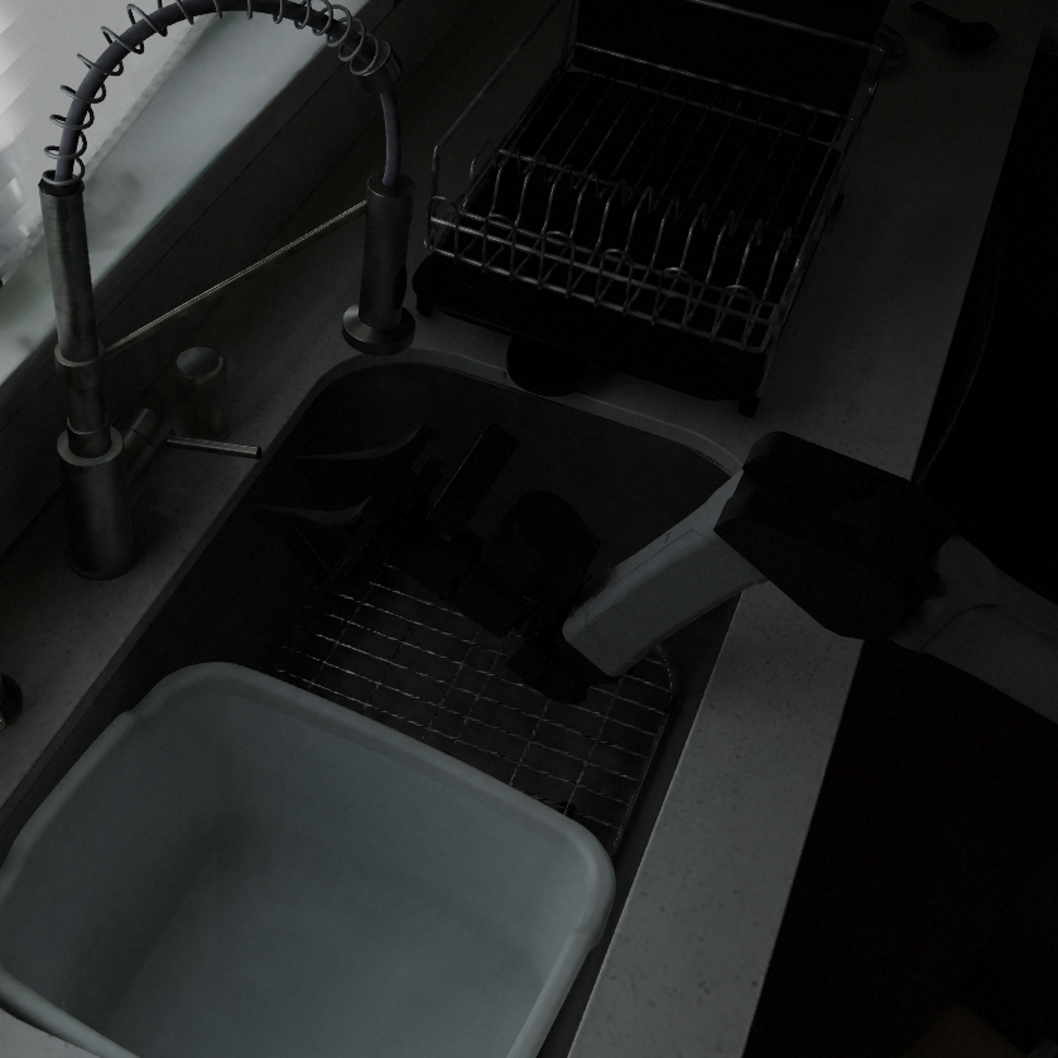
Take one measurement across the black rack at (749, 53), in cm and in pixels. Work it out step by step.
Physical size ≈ 29.0 cm
Edge pixels: (578, 7), (860, 83)
Apparent size = √((860 − 578)² + (83 − 7)²) = 292 px
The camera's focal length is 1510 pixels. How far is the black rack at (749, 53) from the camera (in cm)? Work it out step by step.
Depth = focal length × physical size ÷ apparent size = 1510 × 29.0 ÷ 292 = 150.0 cm
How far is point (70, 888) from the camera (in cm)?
108.9
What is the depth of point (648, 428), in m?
1.319
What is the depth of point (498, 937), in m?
1.183
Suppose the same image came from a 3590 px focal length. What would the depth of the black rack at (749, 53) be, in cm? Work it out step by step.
Depth = focal length × physical size ÷ apparent size = 3590 × 29.0 ÷ 292 = 356.5 cm
